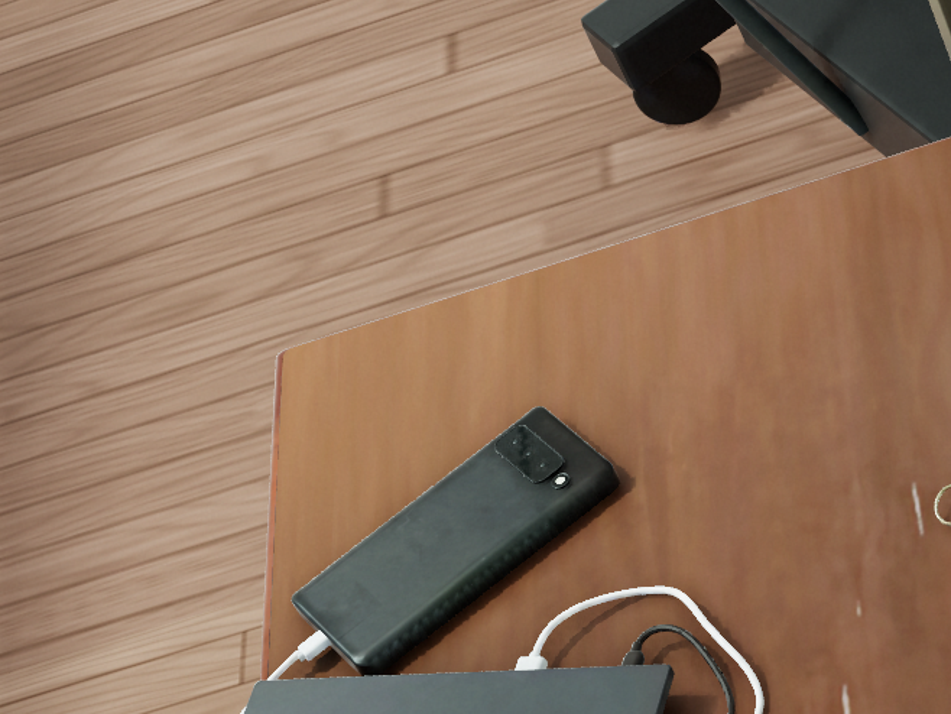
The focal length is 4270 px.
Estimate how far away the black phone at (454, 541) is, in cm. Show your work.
Actual size ~ 16.4 cm
Edge pixels: (329, 640), (583, 440)
Size in the image = sqrt((583 - 329)**2 + (640 - 440)**2) = 323 px
Distance from the camera = focal length * actual size / size in the image = 4270 * 16.4 / 323 = 216.8 cm
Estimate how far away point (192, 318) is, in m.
3.70
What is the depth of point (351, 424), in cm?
228.6
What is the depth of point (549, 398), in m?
2.24
